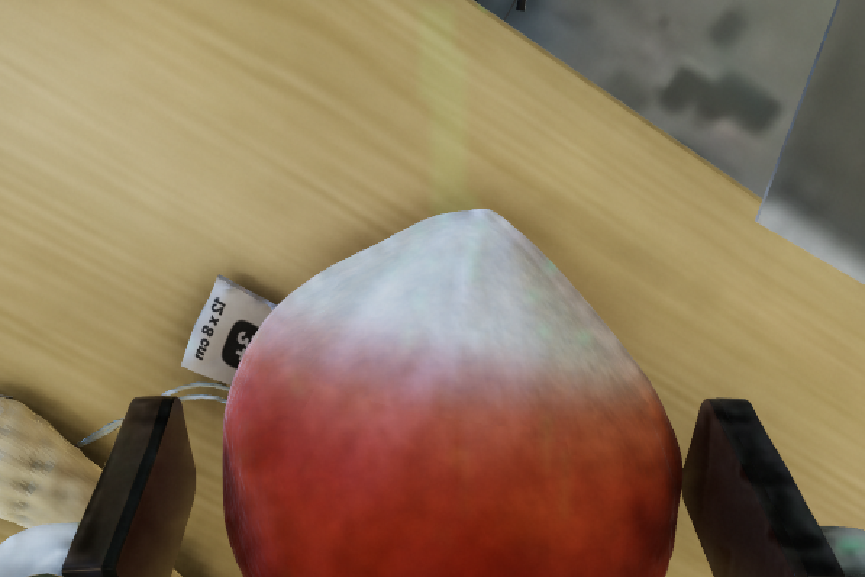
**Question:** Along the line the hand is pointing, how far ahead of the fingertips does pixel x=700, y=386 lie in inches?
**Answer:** Approx. 0.8 inches.

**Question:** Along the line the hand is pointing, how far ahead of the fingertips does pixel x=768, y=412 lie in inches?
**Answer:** Approx. 0.8 inches.

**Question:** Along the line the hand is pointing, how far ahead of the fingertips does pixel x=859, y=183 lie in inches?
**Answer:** Approx. 0.3 inches.

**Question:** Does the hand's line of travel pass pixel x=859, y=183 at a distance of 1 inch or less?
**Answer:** No

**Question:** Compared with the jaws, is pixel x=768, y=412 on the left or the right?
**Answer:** I'm going with right.

